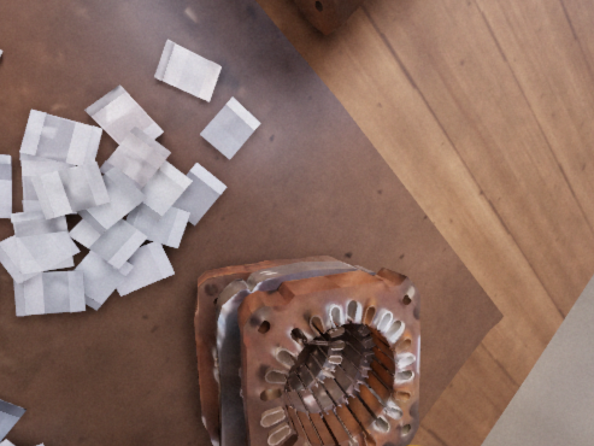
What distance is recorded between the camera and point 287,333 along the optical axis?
0.493 ft

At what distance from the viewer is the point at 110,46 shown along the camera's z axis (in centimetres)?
17.4

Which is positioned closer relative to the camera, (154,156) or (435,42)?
(154,156)

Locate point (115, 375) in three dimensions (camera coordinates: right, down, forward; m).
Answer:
(-0.121, 0.102, 0.191)

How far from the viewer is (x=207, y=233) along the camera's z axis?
20.3 centimetres

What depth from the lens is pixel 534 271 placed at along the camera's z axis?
33.3cm

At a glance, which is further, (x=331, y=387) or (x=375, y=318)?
(x=331, y=387)

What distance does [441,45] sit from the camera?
25.9 cm

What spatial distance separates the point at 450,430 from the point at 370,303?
26.7 cm

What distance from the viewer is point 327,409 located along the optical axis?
0.632 ft

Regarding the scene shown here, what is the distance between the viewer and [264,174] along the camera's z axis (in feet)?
0.698

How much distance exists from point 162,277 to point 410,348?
170 millimetres

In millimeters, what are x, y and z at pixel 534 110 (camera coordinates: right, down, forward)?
(263, -124, 308)

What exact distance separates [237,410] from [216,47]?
0.771 feet

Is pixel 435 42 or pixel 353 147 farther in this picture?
pixel 435 42

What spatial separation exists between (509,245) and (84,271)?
395mm

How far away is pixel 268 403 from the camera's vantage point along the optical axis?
15.0 centimetres

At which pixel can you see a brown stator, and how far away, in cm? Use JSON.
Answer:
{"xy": [294, 436], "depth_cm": 16.1}
